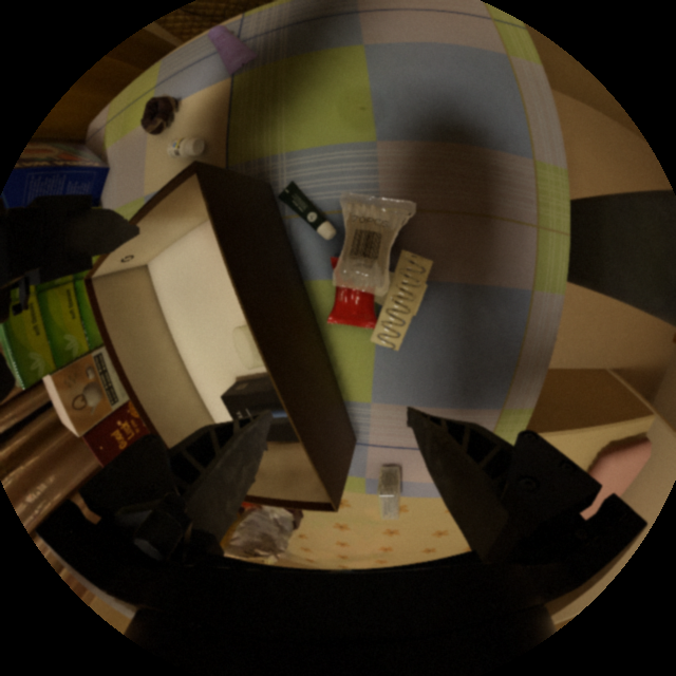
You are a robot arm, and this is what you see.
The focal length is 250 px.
1. What is the distance between the camera and the dark brown scrunchie at (150, 123)? (Unit: inches)
7.3 in.
2. Give me the direct distance from the point at (599, 286) to the dark green small tube at (296, 199). (Unit: inches)
14.0 in.
3. From the camera's point of view, is the point at (616, 315) or the point at (351, 63) farther away?
The point at (616, 315).
4. Who is nearer to the camera, the point at (492, 475) or the point at (599, 286)?
The point at (492, 475).
5. depth from camera for the dark green small tube at (296, 199)
(Unit: inches)
9.0 in.
6. In terms of distance to the camera, which is greater: the point at (193, 110) or the point at (399, 112)?
The point at (193, 110).
7. Give the depth of the point at (401, 334) relative to the camera. (Unit: inches)
8.3 in.
8. Give an estimate of the distance between the point at (492, 475) and the dark brown scrunchie at (150, 123). (Unit: inches)
18.8 in.
